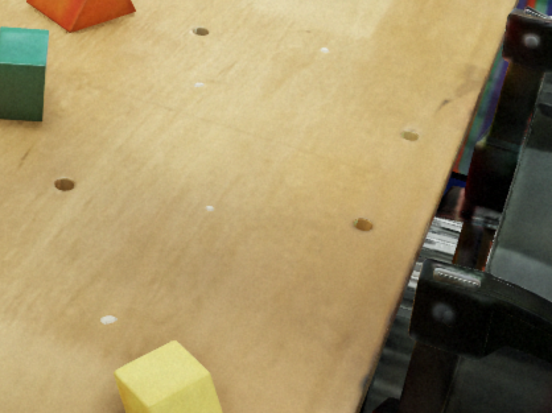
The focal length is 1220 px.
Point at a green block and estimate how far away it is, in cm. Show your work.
Position in the image: (27, 83)
Endpoints: (17, 120), (22, 27)
Size in pixels = √((22 − 17)² + (120 − 27)²) = 93 px
True size ≈ 4.5 cm
Depth = focal length × true size / size in pixels = 1220 × 4.5 / 93 = 59.0 cm
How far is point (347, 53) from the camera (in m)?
0.67
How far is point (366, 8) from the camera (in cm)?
71.2
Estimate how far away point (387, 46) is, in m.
0.68
